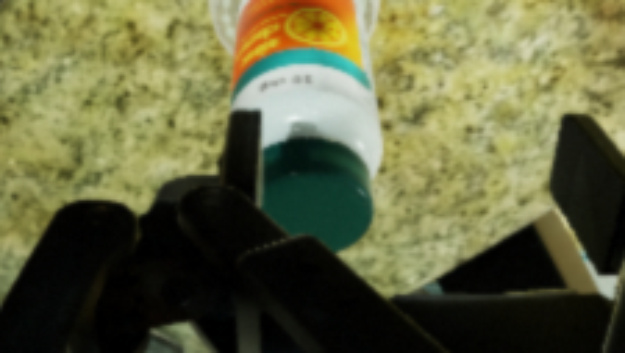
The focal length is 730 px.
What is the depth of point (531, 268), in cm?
72.2
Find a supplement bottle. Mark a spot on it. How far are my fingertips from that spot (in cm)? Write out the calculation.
Where the fingertips would meet: pixel (408, 135), depth ≈ 17.4 cm
Supplement bottle: pixel (301, 73), depth ≈ 22.3 cm
Forward = object depth - fingertip depth = 22.3 - 17.4 = 4.9 cm
Right of the fingertips ≈ -2.7 cm
Down from the fingertips ≈ -1.8 cm
Distance = sqrt(forward^2 + right^2 + down^2) = sqrt(4.9^2 + (-2.7)^2 + (-1.8)^2) = 5.9 cm
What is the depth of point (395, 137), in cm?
60.1
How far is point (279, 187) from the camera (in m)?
0.202
